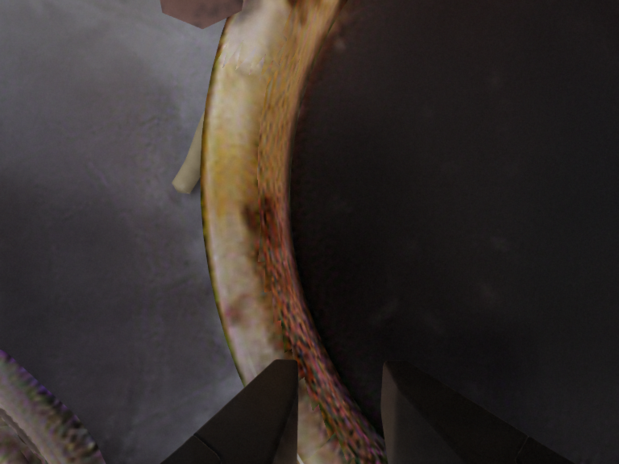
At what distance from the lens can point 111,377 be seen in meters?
0.196

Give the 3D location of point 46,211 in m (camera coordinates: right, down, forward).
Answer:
(-0.086, -0.007, 0.200)

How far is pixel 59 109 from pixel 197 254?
0.220 feet

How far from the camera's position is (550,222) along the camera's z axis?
0.158 metres

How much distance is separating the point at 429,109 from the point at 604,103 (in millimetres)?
47

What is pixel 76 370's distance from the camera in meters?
0.196

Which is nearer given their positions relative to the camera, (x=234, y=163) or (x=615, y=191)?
(x=234, y=163)

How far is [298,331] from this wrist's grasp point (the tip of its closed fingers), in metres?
0.034

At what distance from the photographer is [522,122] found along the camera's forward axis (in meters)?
0.161

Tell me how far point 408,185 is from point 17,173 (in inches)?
5.07

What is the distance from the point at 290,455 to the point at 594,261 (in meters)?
0.107

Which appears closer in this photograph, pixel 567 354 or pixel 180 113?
pixel 567 354

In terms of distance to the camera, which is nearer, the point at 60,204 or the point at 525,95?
the point at 525,95

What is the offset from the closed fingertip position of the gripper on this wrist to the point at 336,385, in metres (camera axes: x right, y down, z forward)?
(0.001, 0.009, 0.038)

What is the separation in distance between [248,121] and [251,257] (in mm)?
30

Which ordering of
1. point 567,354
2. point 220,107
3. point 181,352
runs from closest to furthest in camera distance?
1. point 220,107
2. point 567,354
3. point 181,352

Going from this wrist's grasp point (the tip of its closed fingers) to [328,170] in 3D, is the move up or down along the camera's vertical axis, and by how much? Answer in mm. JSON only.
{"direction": "up", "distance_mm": 44}

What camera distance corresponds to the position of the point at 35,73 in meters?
0.204

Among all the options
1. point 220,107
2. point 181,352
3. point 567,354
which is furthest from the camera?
point 181,352

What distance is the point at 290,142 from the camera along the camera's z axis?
0.159m

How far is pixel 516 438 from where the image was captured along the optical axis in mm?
75

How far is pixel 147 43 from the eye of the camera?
206 millimetres

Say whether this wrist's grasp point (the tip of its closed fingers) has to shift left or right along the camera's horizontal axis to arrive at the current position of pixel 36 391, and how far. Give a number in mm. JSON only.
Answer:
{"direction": "left", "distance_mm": 62}

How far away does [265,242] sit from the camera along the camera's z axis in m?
0.139

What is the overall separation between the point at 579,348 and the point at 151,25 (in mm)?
165

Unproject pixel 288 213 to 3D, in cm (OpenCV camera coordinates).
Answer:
(-0.5, -0.5, 15.7)

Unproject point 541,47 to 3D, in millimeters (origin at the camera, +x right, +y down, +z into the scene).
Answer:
(62, -49, 163)
